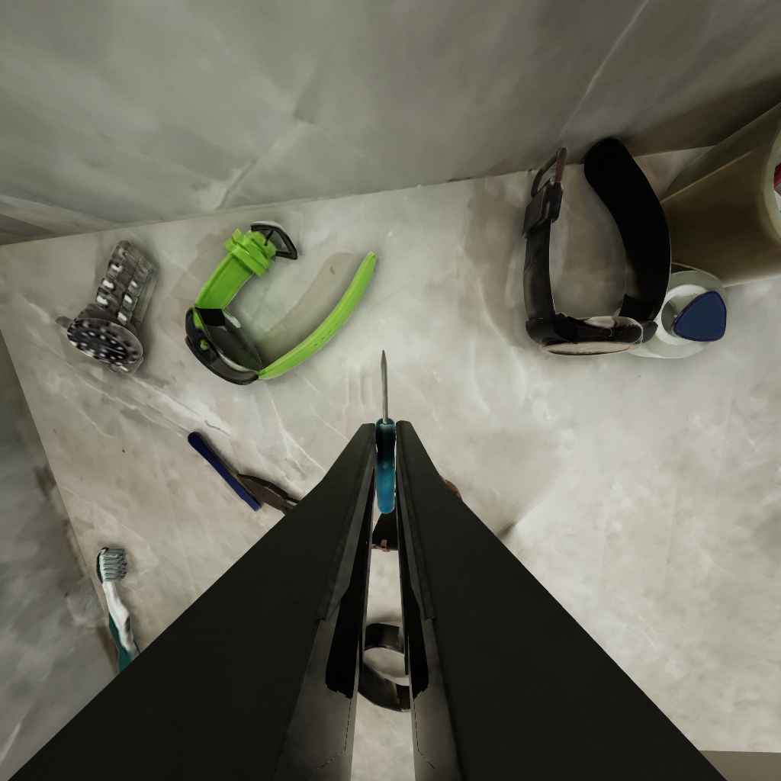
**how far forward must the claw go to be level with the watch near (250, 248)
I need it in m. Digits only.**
0.116

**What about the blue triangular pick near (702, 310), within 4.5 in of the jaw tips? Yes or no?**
No

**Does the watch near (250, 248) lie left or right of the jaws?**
left

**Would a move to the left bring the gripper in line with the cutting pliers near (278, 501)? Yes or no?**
Yes

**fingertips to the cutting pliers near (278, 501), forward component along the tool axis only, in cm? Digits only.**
4.3

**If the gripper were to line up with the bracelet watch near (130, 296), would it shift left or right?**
left

